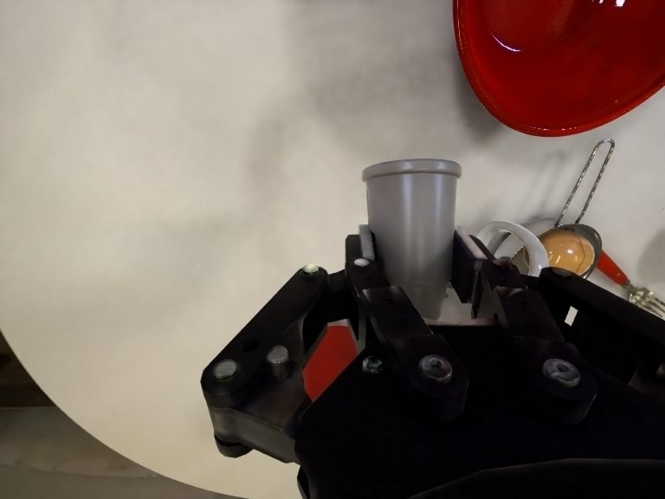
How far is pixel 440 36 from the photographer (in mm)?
207

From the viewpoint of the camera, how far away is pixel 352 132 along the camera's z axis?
23.0cm

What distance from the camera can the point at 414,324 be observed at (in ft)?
0.28

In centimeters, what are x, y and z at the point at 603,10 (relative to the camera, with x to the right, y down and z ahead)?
(17.0, -15.0, 20.6)

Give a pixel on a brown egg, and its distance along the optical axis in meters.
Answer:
[584,245], 0.277 meters

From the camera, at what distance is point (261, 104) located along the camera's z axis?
8.28 inches

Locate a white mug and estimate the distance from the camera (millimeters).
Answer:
(542, 258), 226 millimeters

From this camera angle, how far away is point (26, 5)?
6.57 inches

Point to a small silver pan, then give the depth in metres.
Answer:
[566,224], 0.275 metres

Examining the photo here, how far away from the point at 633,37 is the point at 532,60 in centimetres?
5.4

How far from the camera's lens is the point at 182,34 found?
184 millimetres

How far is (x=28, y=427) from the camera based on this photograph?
1.15 meters

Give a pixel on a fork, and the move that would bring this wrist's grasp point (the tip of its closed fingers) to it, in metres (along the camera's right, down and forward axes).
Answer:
[603, 262], offset (0.238, 0.017, 0.165)

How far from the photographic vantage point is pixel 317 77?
0.21 m

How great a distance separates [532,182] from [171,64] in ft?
0.93

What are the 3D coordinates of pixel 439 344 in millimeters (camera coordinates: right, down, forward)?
(24, 22, 75)

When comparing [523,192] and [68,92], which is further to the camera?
[523,192]

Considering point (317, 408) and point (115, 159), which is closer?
point (317, 408)

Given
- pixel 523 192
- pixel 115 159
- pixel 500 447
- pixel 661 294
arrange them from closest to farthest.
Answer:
1. pixel 500 447
2. pixel 115 159
3. pixel 523 192
4. pixel 661 294

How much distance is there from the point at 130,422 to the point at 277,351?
38.4 cm

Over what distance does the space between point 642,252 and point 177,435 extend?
22.18 inches
